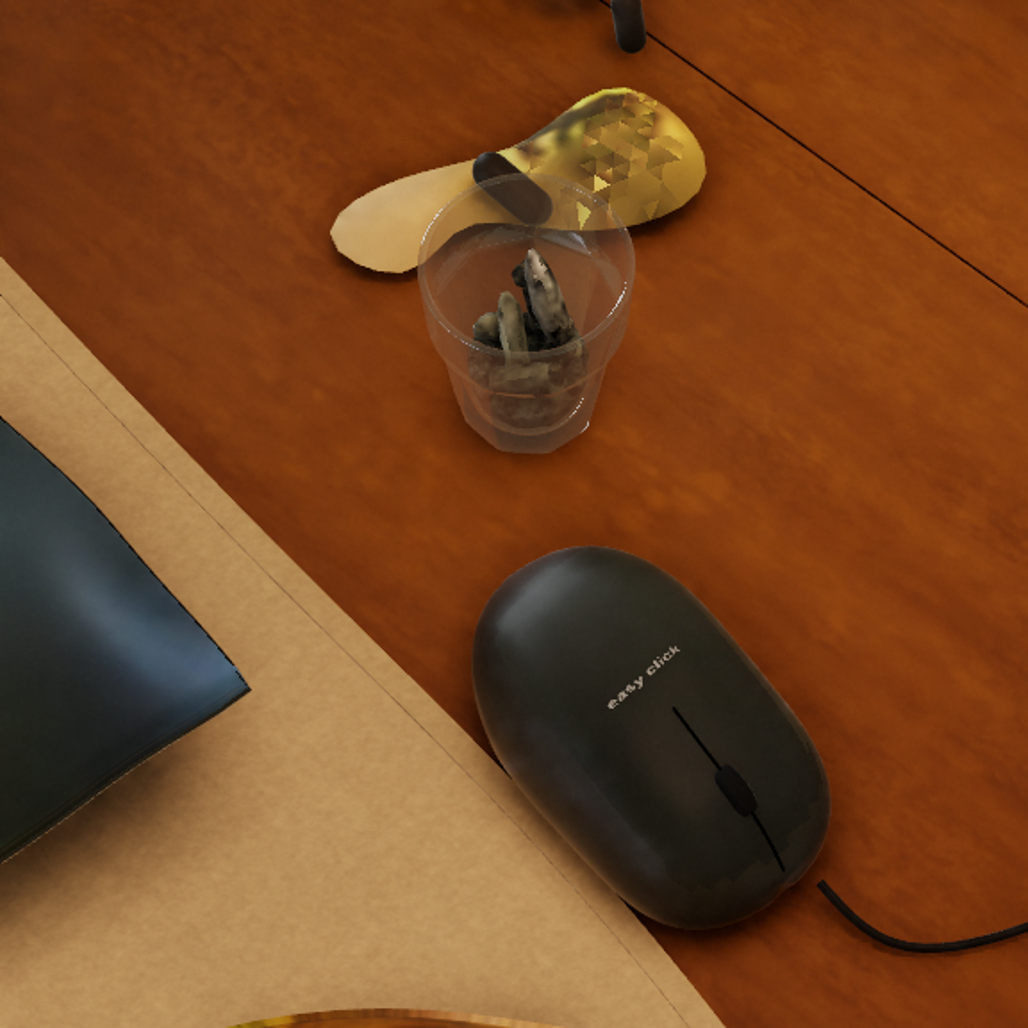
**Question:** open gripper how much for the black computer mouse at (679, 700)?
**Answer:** 0.061 meters

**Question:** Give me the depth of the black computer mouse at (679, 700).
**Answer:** 1.105 meters

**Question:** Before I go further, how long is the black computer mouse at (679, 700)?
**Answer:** 0.103 meters

